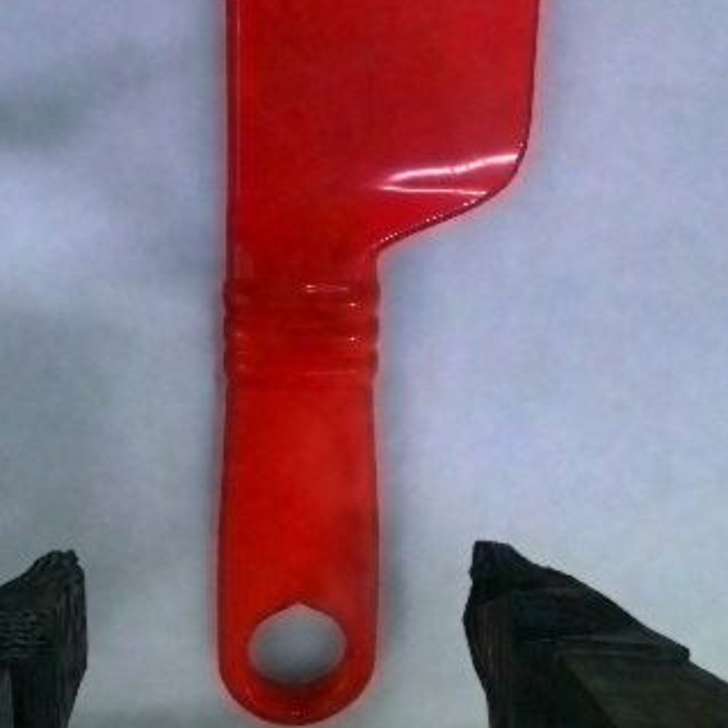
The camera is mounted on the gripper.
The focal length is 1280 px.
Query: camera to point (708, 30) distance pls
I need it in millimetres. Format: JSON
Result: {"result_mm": 168}
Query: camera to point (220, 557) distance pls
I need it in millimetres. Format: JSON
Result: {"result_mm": 197}
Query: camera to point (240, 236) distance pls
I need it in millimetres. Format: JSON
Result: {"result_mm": 171}
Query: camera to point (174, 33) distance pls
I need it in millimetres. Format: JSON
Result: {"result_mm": 163}
